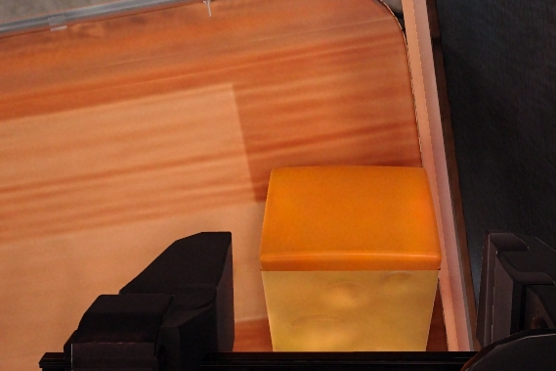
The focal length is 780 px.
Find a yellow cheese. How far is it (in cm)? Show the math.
Position in the image: (334, 278)
Edge pixels: (258, 258), (441, 258)
Apparent span = 441 - 258 = 183 px
True span ~ 3.8 cm
Depth = focal length * true span / apparent span = 780 * 3.8 / 183 = 16.2 cm
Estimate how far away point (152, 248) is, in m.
0.197
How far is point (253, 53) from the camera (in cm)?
18.4
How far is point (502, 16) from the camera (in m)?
0.391
